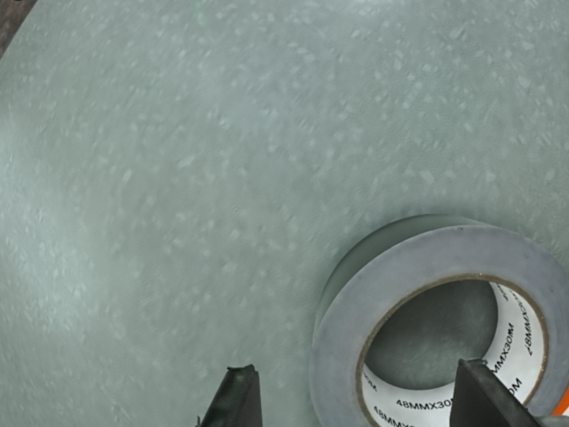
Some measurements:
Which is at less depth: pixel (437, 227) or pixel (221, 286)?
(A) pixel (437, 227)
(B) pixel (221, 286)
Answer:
A
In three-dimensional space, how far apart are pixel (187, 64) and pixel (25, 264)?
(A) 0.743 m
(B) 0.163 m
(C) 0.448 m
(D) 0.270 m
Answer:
B
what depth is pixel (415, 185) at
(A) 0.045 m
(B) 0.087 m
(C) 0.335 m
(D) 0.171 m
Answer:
D
